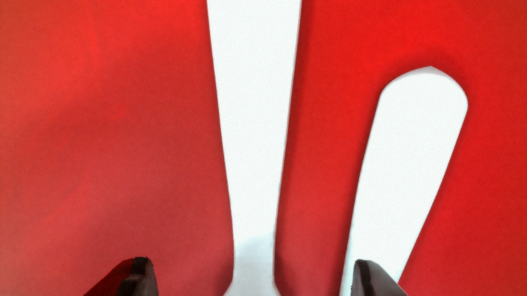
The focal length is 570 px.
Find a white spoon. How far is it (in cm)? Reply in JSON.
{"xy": [393, 167], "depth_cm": 14.5}
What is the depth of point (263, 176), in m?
0.15
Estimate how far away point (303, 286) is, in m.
0.18
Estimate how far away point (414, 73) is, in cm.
13.6
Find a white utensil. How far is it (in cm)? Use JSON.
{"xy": [246, 71], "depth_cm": 13.6}
